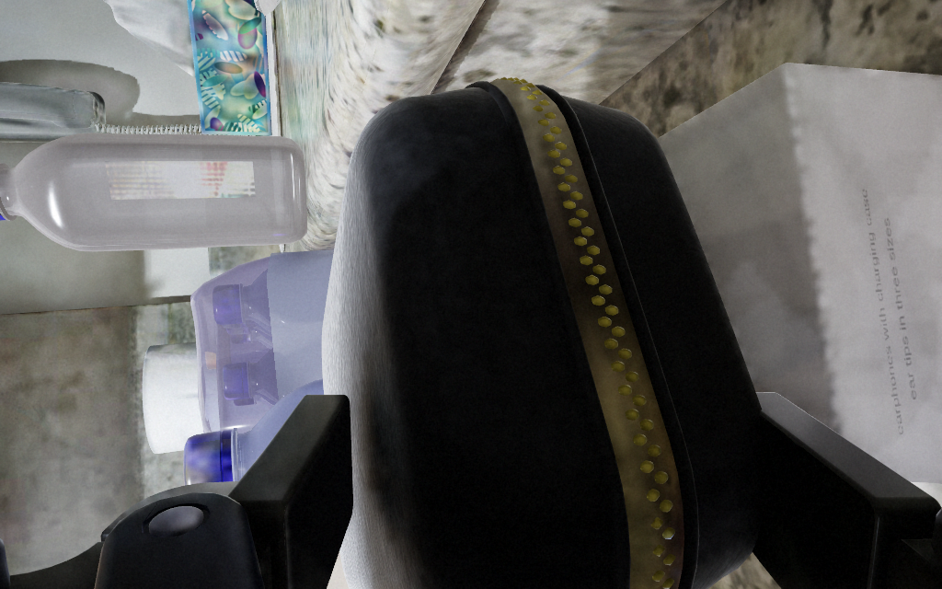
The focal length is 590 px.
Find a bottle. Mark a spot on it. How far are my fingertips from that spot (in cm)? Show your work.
Where the fingertips would meet: at (537, 438), depth: about 10.5 cm
Bottle: at (105, 215), depth: about 32.5 cm
Ahead = object depth - fingertip depth = 32.5 - 10.5 = 22.0 cm
Right of the fingertips: about -21.2 cm
Down from the fingertips: about -6.8 cm
Total distance = sqrt(ahead^2 + right^2 + down^2) = sqrt(22.0^2 + (-21.2)^2 + (-6.8)^2) = 31.3 cm
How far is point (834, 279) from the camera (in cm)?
11.2
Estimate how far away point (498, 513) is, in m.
0.071
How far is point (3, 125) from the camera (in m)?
0.868
